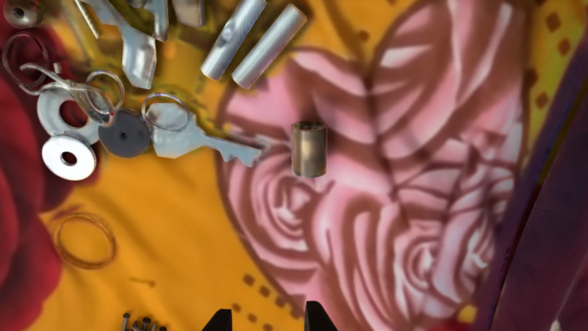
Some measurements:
### Report the depth value at the metal bushing near (302, 147).
[A] 13.2cm
[B] 18.7cm
B

### Depth check: which is nearer the camera, point (527, 229) or the thin ring near (76, 216)?
[A] point (527, 229)
[B] the thin ring near (76, 216)
A

### What is the true 3D distance from the thin ring near (76, 216) to the dark grey disc near (125, 131)?
[A] 2.6cm
[B] 4.9cm
[C] 0.8cm
[D] 1.4cm
B

### What's the distance from my viewpoint to point (116, 134)?
[A] 38.1cm
[B] 19.3cm
[C] 27.1cm
[D] 53.6cm
B

### closer to camera: point (569, 301) or the dark grey disc near (125, 131)?
[A] point (569, 301)
[B] the dark grey disc near (125, 131)
A

